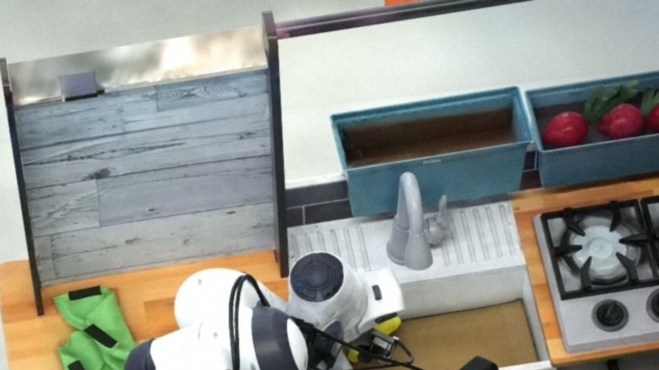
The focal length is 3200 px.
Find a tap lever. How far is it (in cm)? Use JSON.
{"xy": [436, 231], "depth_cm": 434.9}
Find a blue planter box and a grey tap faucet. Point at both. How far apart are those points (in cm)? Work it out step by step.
Blue planter box: at (450, 155), depth ≈ 428.5 cm
Grey tap faucet: at (419, 250), depth ≈ 421.2 cm
Gap in the image plane ≈ 13.4 cm
Depth gap = 428.5 - 421.2 = 7.3 cm
Distance = sqrt(gap in the image plane^2 + depth gap^2) = sqrt(13.4^2 + 7.3^2) = 15.3 cm
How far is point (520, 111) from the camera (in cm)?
433.0
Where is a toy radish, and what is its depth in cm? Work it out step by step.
Location: (565, 124)
Opposite edges: (551, 145), (619, 85)
Size in the image = sqrt((619 - 551)^2 + (145 - 85)^2) = 91 px
Physical size ≈ 12.5 cm
Depth = focal length * physical size / size in the image = 3200 * 12.5 / 91 = 439.6 cm
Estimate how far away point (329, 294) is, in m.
4.07
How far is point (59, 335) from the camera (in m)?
4.34
